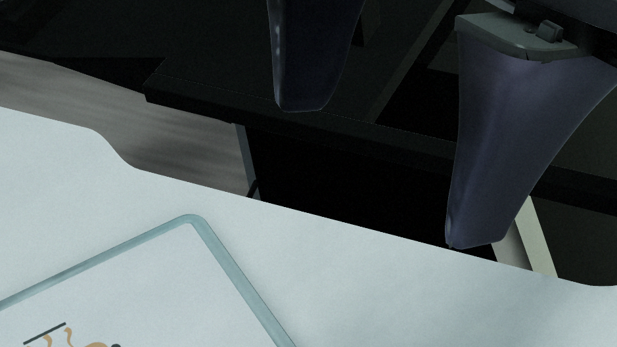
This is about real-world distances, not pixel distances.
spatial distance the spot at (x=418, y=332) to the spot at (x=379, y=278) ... 5 centimetres
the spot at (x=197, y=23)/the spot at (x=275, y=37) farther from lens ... the spot at (x=197, y=23)
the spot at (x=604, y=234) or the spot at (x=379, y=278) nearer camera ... the spot at (x=379, y=278)
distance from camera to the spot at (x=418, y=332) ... 61 centimetres
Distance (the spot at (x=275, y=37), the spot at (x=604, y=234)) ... 81 centimetres
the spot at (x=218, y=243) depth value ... 66 centimetres
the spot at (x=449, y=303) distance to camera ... 62 centimetres
